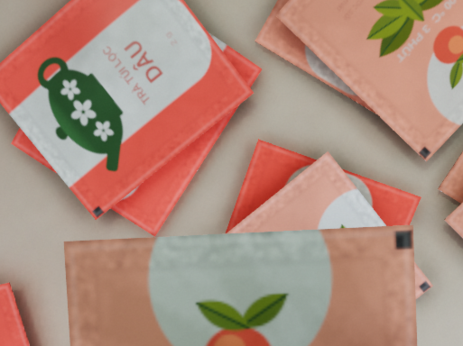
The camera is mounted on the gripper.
I'm about to grab the red tea packet @ (x=113, y=98). How wide is it?
75 mm.
